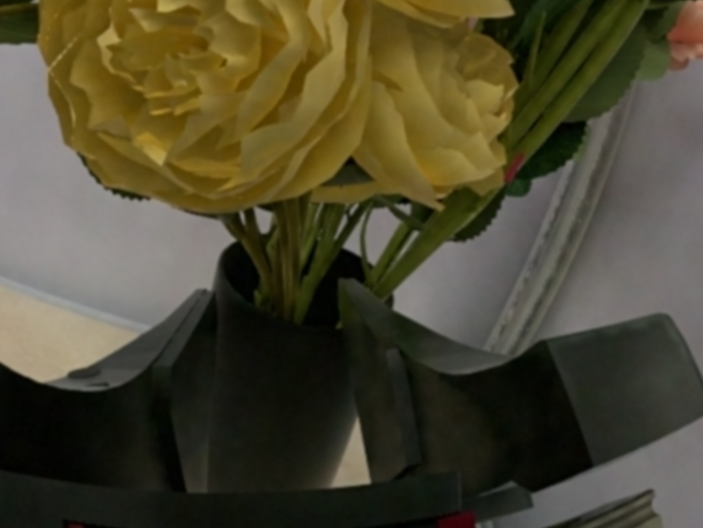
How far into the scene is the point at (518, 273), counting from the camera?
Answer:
about 384 mm
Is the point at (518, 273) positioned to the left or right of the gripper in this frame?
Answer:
right
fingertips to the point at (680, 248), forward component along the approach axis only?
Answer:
about 27 mm
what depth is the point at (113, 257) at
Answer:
about 412 mm
